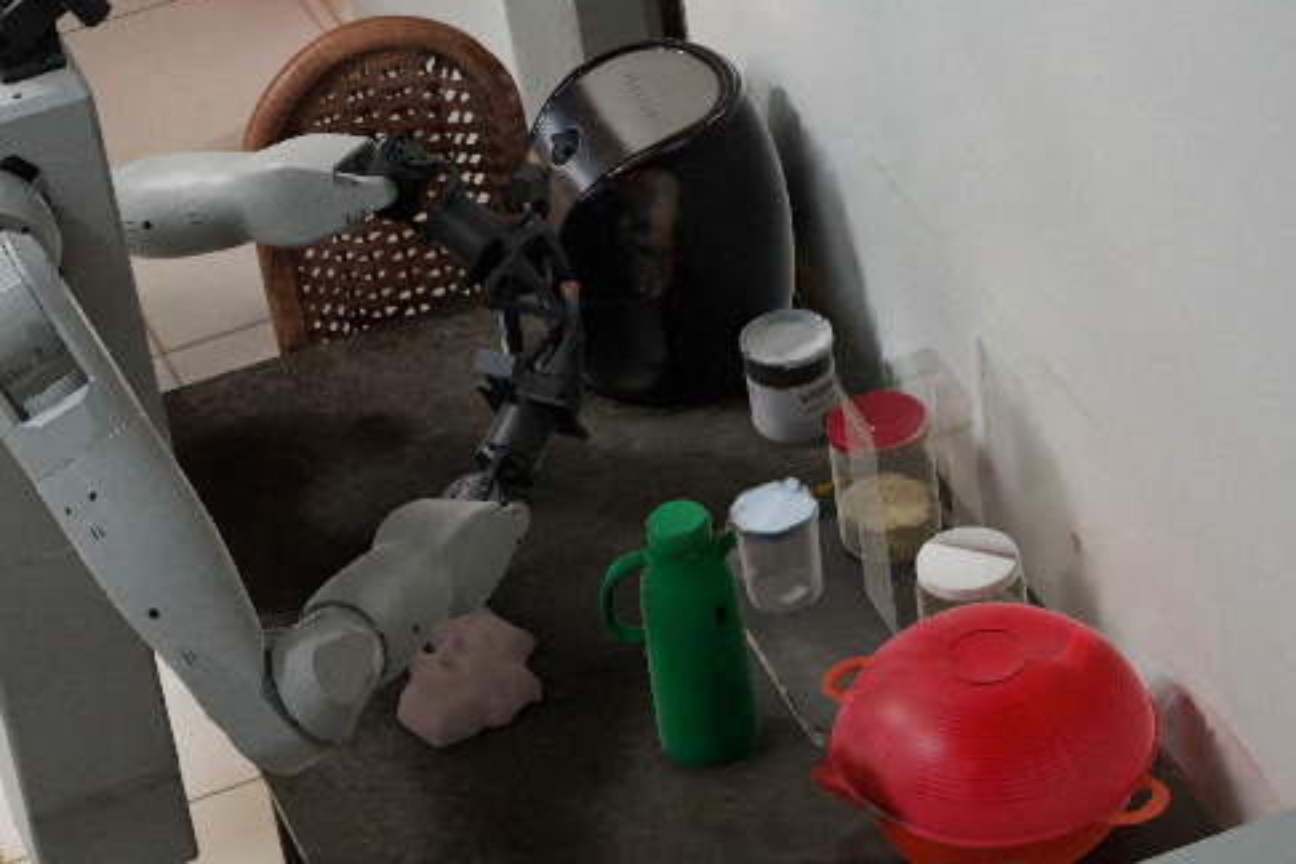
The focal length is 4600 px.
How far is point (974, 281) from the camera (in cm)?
440.1
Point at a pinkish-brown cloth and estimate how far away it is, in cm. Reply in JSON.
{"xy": [468, 694], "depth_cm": 443.3}
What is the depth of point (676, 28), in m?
6.04
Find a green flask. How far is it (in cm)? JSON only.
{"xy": [718, 670], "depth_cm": 427.3}
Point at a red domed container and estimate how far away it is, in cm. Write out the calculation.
Pixel: (1001, 694)
Edge pixels: (864, 668), (1133, 790)
Apparent size = sqrt((1133 - 864)**2 + (790 - 668)**2) = 295 px
True size ~ 26.5 cm
Depth = focal length * true size / apparent size = 4600 * 26.5 / 295 = 413.2 cm
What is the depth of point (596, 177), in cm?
471.4
